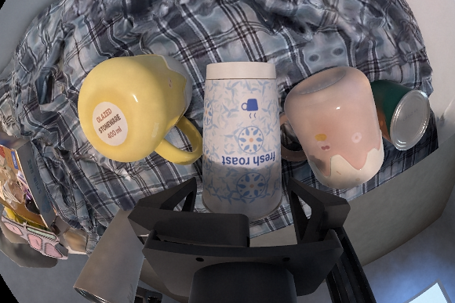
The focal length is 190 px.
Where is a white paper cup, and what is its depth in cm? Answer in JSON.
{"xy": [249, 100], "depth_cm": 13.7}
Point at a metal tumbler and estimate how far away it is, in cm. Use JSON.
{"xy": [116, 249], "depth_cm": 18.5}
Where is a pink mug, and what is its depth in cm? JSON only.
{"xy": [328, 130], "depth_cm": 13.3}
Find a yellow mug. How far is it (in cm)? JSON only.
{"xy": [141, 108], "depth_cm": 10.9}
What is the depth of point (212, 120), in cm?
14.8
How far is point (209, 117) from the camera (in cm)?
15.0
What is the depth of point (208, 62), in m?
0.18
